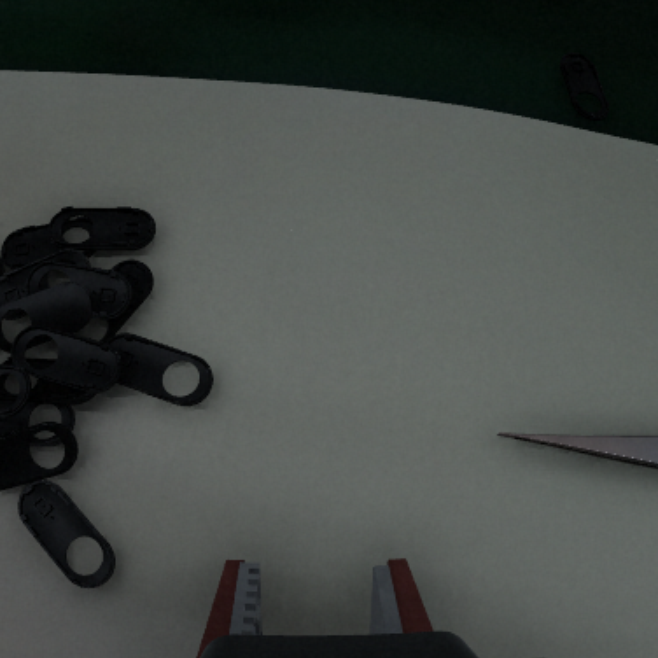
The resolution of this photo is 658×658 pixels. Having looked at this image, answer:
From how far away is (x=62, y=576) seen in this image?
154mm

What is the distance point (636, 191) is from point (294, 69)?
4.91 inches

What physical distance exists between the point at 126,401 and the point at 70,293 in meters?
0.033

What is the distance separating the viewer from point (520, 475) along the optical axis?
167 millimetres

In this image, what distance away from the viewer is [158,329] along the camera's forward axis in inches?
7.06

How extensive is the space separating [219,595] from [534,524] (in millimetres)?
85

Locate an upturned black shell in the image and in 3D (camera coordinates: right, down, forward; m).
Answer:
(74, 300), at (-0.069, -0.007, 0.172)

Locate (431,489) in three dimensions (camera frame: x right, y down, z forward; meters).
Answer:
(0.026, 0.041, 0.165)

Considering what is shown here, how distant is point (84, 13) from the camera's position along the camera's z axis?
0.233 metres

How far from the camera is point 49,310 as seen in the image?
0.172 m

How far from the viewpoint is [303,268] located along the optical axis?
18.7 centimetres

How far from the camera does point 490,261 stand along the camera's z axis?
0.622ft

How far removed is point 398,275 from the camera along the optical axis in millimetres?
187

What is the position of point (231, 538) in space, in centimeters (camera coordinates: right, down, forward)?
(-2.4, 5.2, 16.0)
